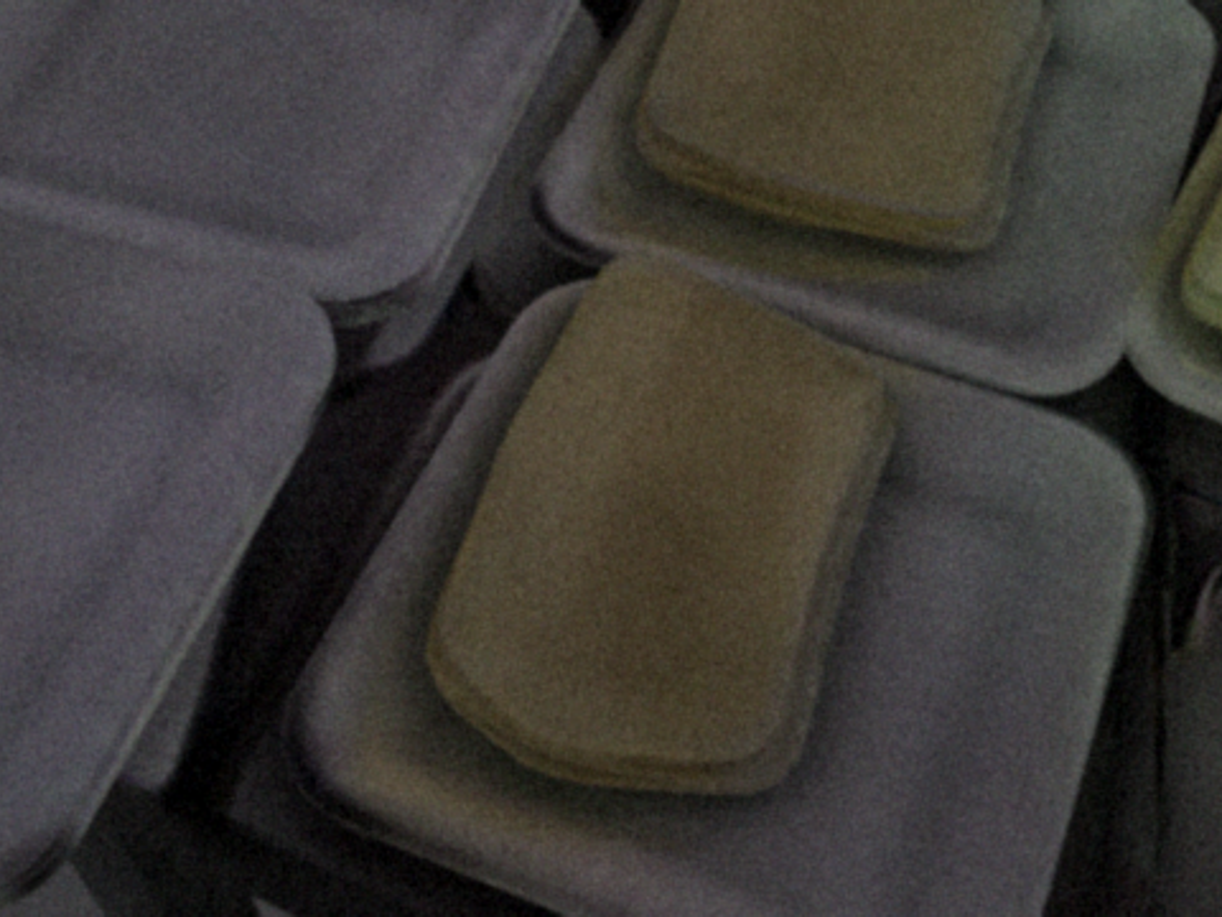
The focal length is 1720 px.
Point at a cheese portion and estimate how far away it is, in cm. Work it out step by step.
Location: (650, 612)
Opposite edges: (491, 468), (837, 610)
Apparent size = sqrt((837 - 491)^2 + (610 - 468)^2) = 374 px
Actual size ≈ 7.5 cm
Depth = focal length * actual size / apparent size = 1720 * 7.5 / 374 = 34.5 cm
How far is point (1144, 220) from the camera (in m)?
0.401
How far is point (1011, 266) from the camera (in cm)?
40.9
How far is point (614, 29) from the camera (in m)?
0.466
